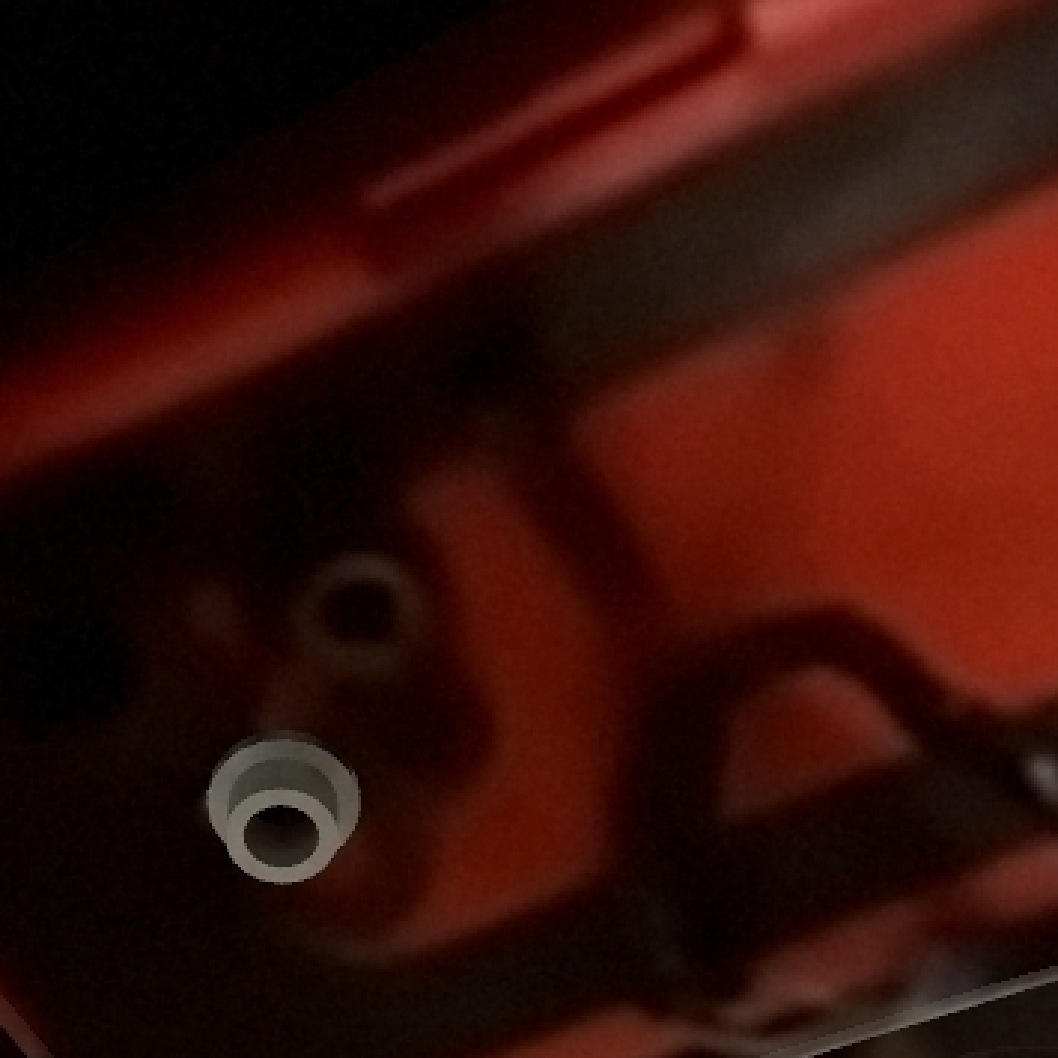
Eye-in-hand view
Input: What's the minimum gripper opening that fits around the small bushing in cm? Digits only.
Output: 1.2
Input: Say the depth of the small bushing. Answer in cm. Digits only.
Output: 14.7
